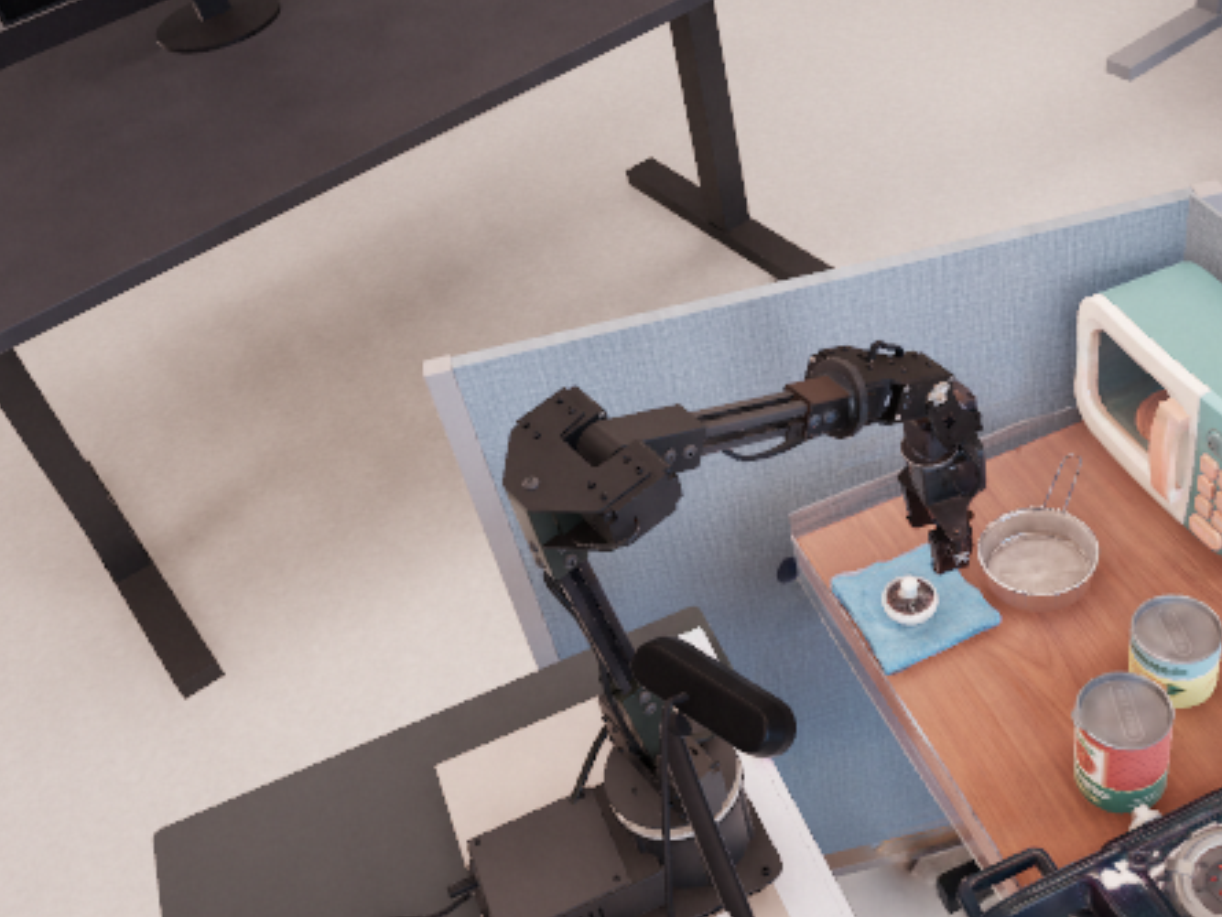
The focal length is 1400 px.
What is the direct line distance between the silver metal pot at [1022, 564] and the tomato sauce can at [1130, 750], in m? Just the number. 0.257
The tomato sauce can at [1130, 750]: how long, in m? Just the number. 0.098
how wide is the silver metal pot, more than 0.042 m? Yes.
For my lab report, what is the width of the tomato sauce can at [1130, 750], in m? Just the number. 0.064
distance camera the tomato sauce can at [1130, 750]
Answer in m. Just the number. 0.951
